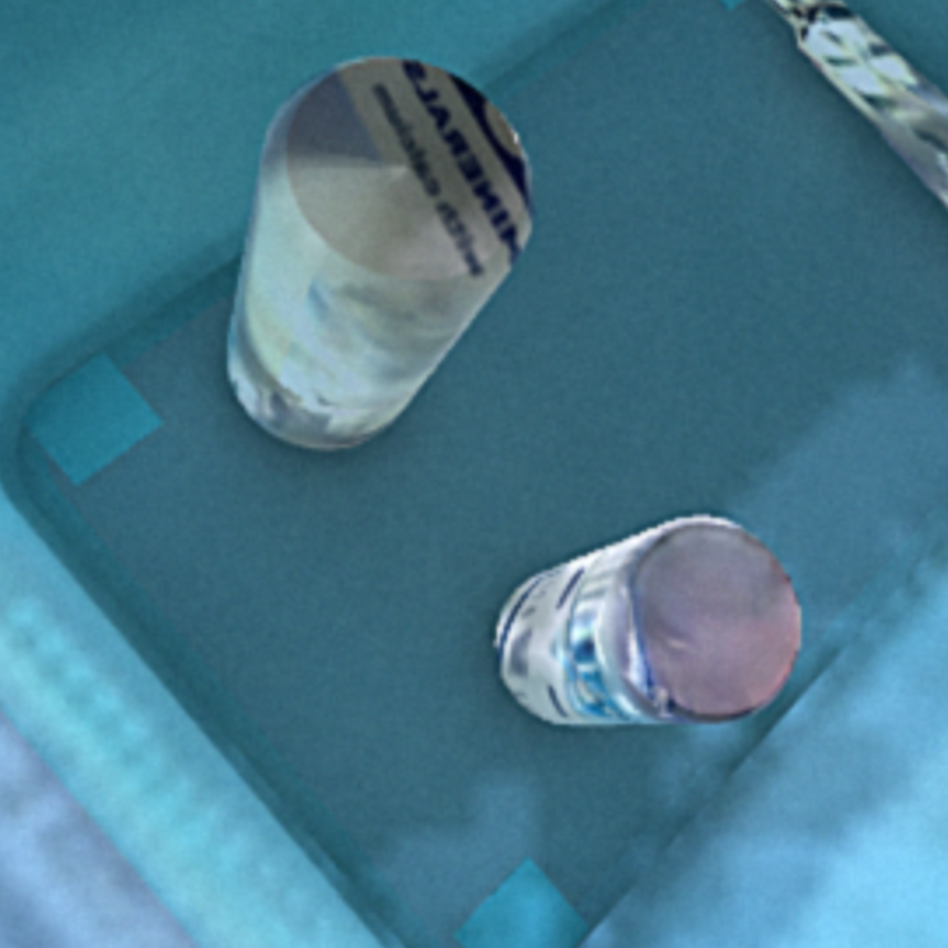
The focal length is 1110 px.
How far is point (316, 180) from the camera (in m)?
0.16
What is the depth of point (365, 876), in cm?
22.8
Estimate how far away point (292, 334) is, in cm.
18.5
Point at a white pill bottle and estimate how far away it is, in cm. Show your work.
Position in the image: (351, 166)
Edges: (248, 233), (503, 279)
Size in the image = √((503 − 248)² + (279 − 233)²) = 259 px
Real size ≈ 4.1 cm
Depth = focal length × real size ÷ size in the image = 1110 × 4.1 ÷ 259 = 17.6 cm
